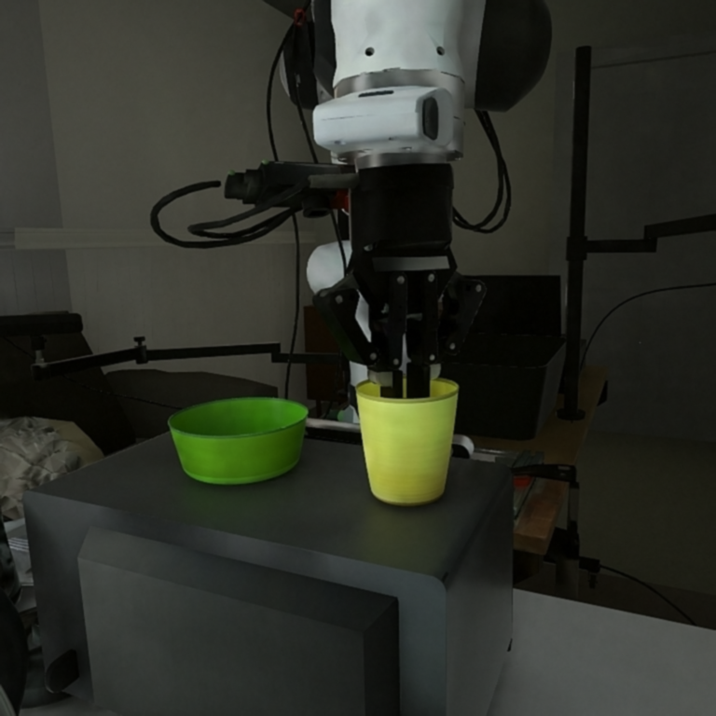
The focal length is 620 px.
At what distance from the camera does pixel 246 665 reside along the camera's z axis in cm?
40.3

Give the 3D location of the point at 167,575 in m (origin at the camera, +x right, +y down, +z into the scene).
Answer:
(-0.131, 0.149, 0.423)

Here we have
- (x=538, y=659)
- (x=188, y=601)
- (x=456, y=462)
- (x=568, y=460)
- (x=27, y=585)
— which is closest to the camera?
(x=188, y=601)

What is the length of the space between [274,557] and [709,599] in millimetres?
2039

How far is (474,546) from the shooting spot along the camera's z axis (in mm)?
415

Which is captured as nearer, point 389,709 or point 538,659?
point 389,709

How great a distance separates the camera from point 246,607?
39.3 centimetres

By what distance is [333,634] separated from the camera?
0.368 meters

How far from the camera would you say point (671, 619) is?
1858 millimetres

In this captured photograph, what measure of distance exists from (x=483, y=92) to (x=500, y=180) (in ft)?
0.407

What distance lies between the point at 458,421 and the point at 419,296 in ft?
3.189

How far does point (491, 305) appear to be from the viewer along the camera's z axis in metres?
1.773

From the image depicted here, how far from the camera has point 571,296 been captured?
130.4 centimetres

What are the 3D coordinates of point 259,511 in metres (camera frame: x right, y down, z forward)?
(-0.072, 0.112, 0.450)

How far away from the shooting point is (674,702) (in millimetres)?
530

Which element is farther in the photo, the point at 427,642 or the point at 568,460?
the point at 568,460

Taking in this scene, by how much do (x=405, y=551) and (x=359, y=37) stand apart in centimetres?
32.1
